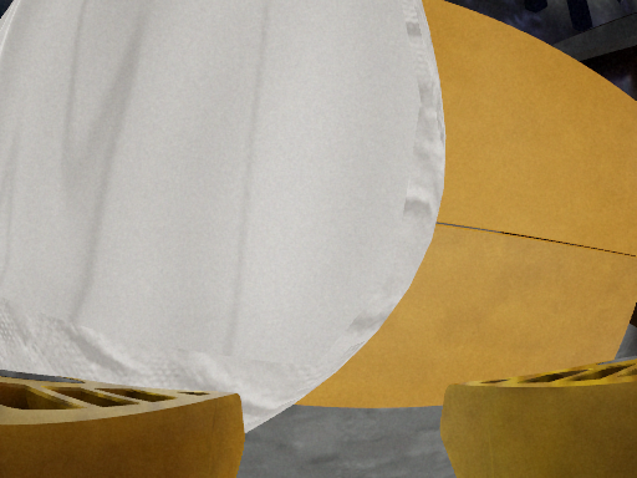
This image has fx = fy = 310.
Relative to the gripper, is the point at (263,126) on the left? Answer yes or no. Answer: Yes
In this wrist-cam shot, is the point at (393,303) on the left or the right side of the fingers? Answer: Right
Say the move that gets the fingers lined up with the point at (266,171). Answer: 34mm left / 80mm up
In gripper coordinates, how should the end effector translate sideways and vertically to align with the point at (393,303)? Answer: 33mm right / 11mm up
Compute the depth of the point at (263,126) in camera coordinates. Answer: 158mm
